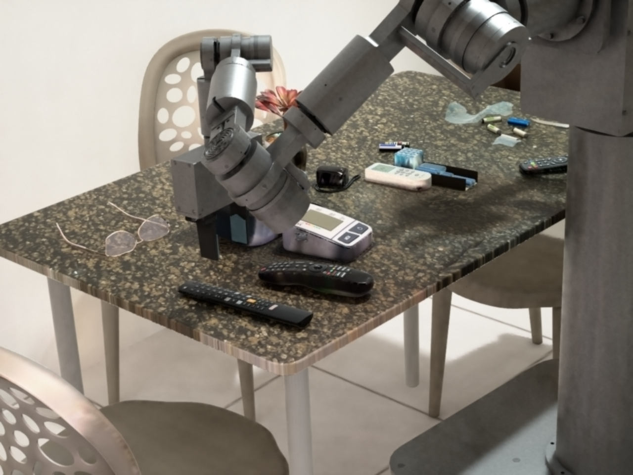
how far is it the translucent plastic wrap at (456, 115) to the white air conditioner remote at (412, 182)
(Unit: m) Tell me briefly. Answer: Roughly 0.41 m.
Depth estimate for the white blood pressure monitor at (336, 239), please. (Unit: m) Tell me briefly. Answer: 2.05 m.
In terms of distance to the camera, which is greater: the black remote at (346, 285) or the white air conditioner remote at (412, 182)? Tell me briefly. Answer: I think the white air conditioner remote.
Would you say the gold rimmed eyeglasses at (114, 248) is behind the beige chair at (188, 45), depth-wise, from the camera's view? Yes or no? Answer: no
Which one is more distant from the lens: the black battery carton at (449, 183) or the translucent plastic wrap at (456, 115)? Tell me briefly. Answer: Probably the translucent plastic wrap.
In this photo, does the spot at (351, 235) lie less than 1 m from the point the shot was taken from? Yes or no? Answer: no
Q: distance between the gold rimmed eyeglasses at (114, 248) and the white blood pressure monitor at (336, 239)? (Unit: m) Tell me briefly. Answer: 0.37 m or so.
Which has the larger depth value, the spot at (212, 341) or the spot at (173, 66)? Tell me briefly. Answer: I think the spot at (173, 66).
